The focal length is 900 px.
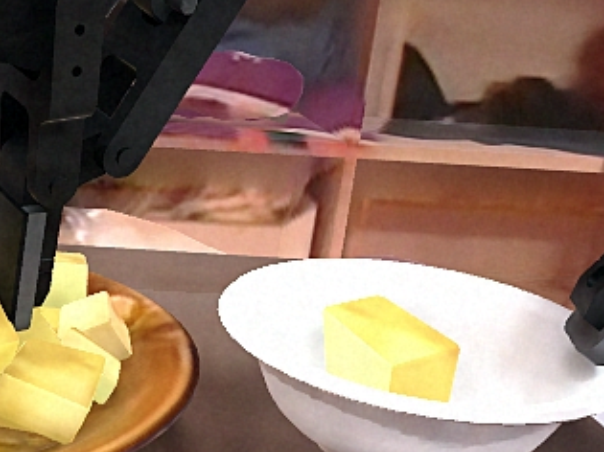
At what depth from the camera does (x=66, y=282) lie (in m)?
0.306

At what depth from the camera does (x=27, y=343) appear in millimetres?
238

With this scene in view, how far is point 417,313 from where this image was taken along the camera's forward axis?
26.3 centimetres

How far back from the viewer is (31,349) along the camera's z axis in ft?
0.774

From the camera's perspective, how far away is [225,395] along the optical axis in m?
0.316

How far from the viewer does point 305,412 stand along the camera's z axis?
20.4cm

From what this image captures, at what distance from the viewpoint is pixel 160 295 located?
1.344ft

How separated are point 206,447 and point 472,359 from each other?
85 millimetres

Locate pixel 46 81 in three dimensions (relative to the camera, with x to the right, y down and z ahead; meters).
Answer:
(-0.055, -0.032, 0.194)

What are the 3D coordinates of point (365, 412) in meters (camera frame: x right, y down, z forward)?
(0.013, 0.039, 0.191)

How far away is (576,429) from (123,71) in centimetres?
18.8

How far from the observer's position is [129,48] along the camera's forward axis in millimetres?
225

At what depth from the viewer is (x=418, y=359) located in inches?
8.76

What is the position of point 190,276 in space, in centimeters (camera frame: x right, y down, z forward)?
(-5.3, 2.4, 42.8)
